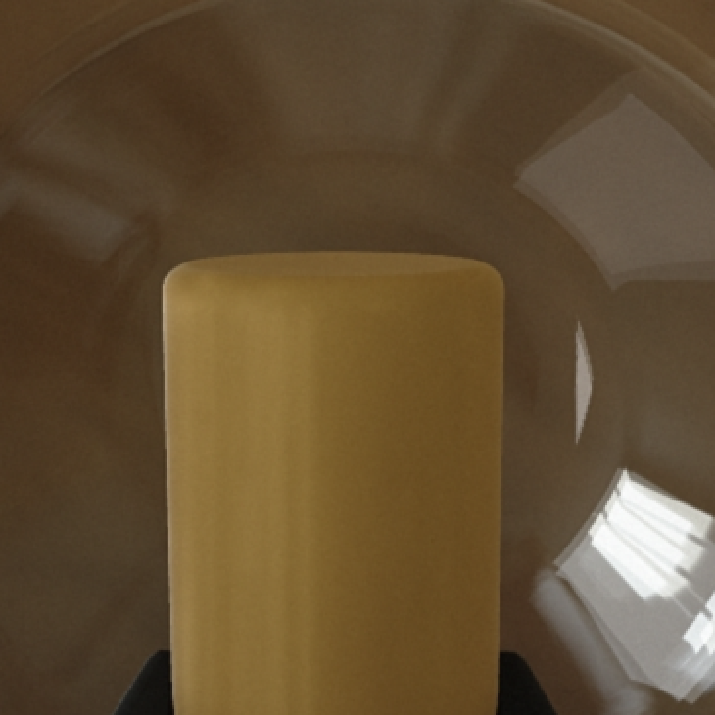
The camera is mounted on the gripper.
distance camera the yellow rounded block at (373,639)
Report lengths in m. Approximately 0.076 m.
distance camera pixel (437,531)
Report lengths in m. Approximately 0.077 m.
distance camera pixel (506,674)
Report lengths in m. Approximately 0.091 m.
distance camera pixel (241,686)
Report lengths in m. Approximately 0.078 m.
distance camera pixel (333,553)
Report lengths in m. Approximately 0.075 m.
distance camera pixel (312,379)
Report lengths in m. Approximately 0.073 m.
